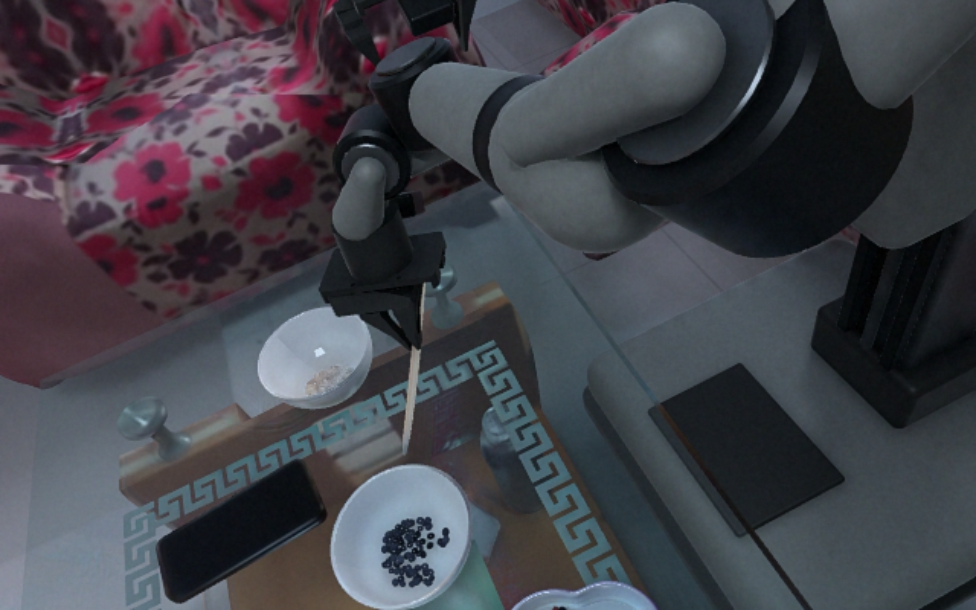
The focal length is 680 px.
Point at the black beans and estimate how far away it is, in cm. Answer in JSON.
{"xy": [409, 532], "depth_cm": 58.8}
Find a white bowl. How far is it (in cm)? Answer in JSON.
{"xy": [371, 583], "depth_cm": 56.7}
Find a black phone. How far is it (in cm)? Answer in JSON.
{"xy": [292, 487], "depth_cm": 65.6}
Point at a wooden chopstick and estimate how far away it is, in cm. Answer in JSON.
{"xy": [412, 366], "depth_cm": 61.9}
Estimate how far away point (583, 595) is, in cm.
51.7
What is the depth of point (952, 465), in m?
0.787
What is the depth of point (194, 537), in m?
0.642
